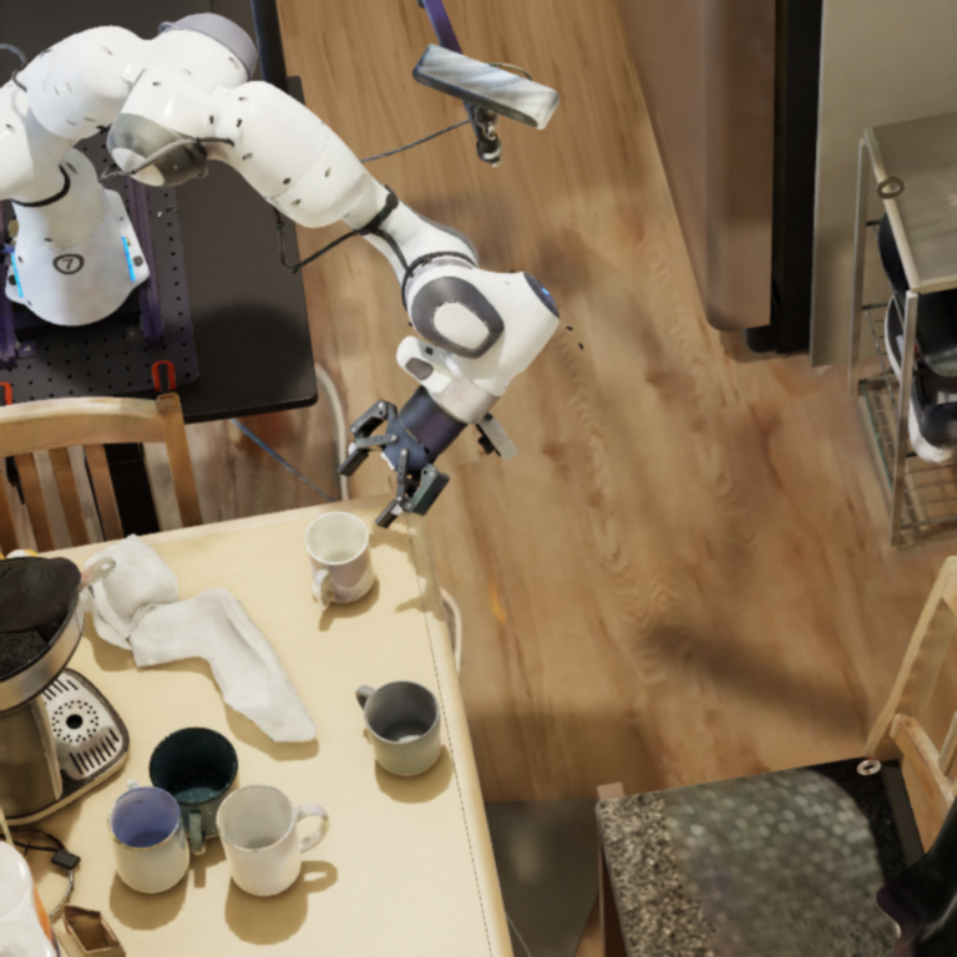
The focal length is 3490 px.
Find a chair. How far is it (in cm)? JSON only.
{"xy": [72, 424], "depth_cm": 440.0}
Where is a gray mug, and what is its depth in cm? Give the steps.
Pixel: (401, 732)
Edge pixels: (391, 681), (421, 772)
Apparent size = sqrt((421 - 391)^2 + (772 - 681)^2) = 96 px
Physical size ≈ 11.7 cm
Distance = focal length * physical size / apparent size = 3490 * 11.7 / 96 = 425.3 cm
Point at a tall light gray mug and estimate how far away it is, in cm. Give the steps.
Pixel: (253, 859)
Edge pixels: (220, 804), (301, 861)
Apparent size = sqrt((301 - 220)^2 + (861 - 804)^2) = 99 px
Physical size ≈ 12.2 cm
Distance = focal length * physical size / apparent size = 3490 * 12.2 / 99 = 430.1 cm
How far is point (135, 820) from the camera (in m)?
4.112
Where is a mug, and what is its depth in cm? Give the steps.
Pixel: (137, 830)
Edge pixels: (135, 780), (159, 890)
Apparent size = sqrt((159 - 135)^2 + (890 - 780)^2) = 113 px
Physical size ≈ 13.3 cm
Distance = focal length * physical size / apparent size = 3490 * 13.3 / 113 = 410.8 cm
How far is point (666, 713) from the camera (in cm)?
510.8
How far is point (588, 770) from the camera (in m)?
5.060
